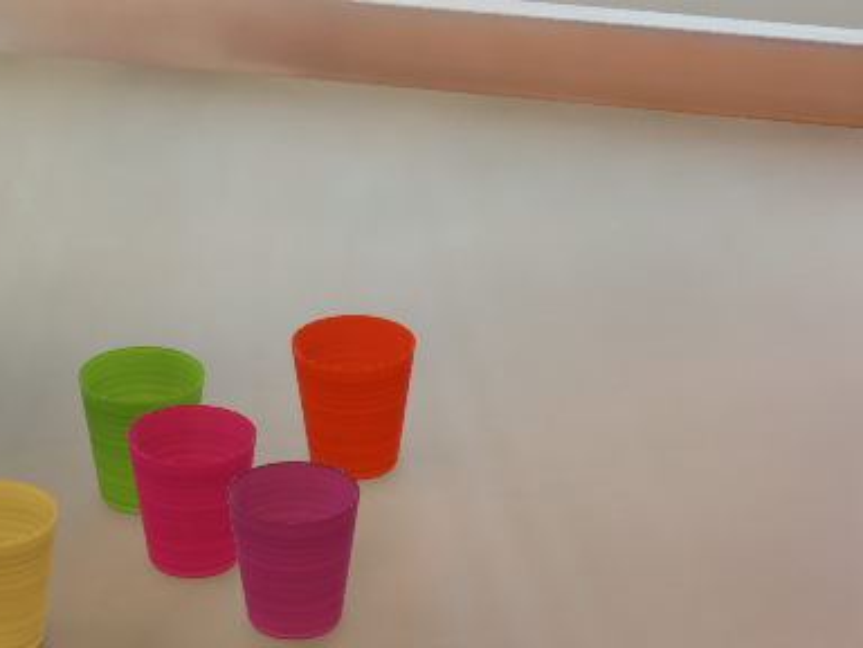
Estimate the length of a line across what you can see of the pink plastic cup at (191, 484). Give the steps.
Physical size: about 10.3 cm
Opposite edges: (191, 405), (191, 578)
Apparent size = 578 - 405 = 173 px
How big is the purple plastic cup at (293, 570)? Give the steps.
Physical size: about 10.2 cm
Opposite edges: (293, 461), (293, 638)
Apparent size = 638 - 461 = 177 px
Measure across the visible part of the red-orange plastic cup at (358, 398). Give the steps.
Physical size: about 6.5 cm
Opposite edges: (299, 398), (406, 398)
Apparent size = 406 - 299 = 107 px
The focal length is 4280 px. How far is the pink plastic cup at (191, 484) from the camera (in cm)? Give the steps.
Depth = focal length * physical size / apparent size = 4280 * 10.3 / 173 = 254.8 cm
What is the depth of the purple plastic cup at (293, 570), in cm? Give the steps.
Depth = focal length * physical size / apparent size = 4280 * 10.2 / 177 = 246.6 cm
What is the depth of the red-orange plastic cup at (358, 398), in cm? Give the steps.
Depth = focal length * physical size / apparent size = 4280 * 6.5 / 107 = 260.0 cm
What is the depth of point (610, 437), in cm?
265.7
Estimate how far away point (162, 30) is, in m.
3.203
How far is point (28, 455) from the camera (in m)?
2.643
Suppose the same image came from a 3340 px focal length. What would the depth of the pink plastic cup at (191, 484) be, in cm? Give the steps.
Depth = focal length * physical size / apparent size = 3340 * 10.3 / 173 = 198.9 cm
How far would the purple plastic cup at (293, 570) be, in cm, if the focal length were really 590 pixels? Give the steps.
Depth = focal length * physical size / apparent size = 590 * 10.2 / 177 = 34.0 cm
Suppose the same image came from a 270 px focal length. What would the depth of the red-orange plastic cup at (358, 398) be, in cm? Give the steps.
Depth = focal length * physical size / apparent size = 270 * 6.5 / 107 = 16.4 cm
